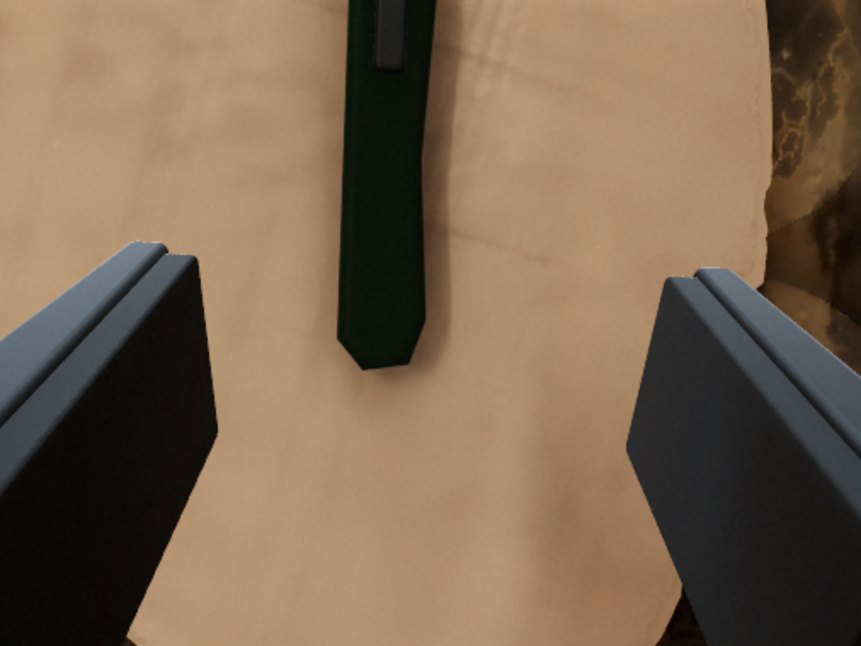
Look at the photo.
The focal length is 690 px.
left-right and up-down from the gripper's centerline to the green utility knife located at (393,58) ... 0.008 meters left, 0.019 meters up
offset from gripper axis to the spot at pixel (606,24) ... 0.048 meters right, 0.026 meters up
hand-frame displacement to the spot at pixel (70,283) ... 0.097 meters left, 0.036 meters down, 0.108 meters forward
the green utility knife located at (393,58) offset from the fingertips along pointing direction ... 0.116 meters
